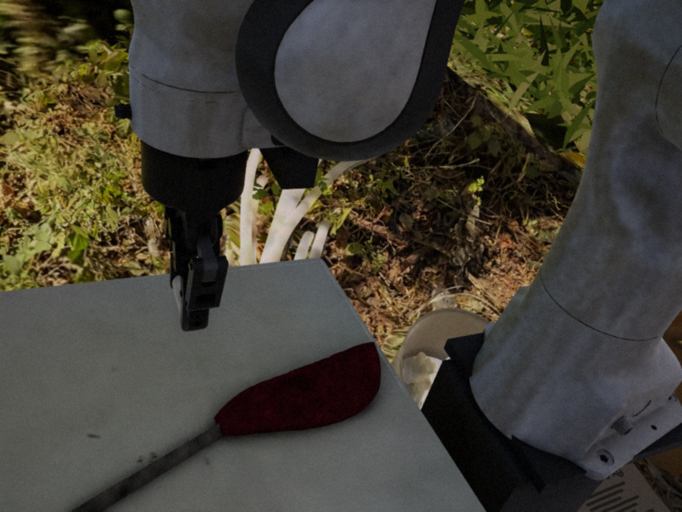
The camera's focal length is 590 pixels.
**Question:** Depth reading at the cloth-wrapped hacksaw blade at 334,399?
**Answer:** 522 mm

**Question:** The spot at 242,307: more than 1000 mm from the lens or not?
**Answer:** nope

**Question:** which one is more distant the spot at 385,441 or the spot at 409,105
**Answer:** the spot at 385,441

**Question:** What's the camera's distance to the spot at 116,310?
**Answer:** 576 mm

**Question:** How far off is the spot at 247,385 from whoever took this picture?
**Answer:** 536 mm

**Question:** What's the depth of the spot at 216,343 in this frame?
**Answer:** 568 mm

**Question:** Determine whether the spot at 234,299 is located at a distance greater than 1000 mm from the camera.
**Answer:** nope

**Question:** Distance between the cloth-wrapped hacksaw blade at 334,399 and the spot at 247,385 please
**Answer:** 81 mm

